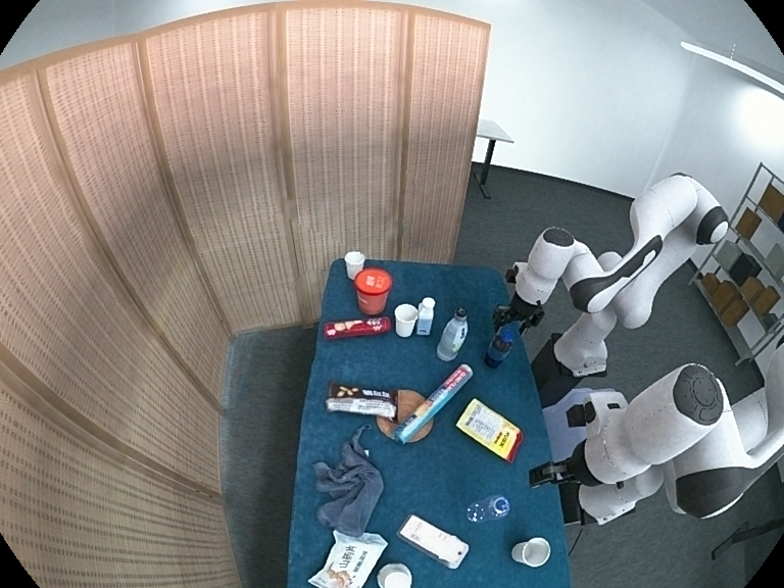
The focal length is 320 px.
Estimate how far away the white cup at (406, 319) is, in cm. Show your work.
True size ≈ 10.4 cm
Endpoints: (406, 304), (406, 336)
Apparent size = 336 − 304 = 32 px
Depth = focal length × true size ÷ apparent size = 320 × 10.4 ÷ 32 = 104.0 cm
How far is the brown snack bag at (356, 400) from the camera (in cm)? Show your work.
True size ≈ 19.5 cm
Endpoints: (327, 397), (398, 406)
Apparent size = √((398 − 327)² + (406 − 397)²) = 72 px
Depth = focal length × true size ÷ apparent size = 320 × 19.5 ÷ 72 = 86.7 cm
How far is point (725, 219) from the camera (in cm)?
42.0
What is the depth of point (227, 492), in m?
1.177
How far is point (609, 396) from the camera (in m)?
0.348
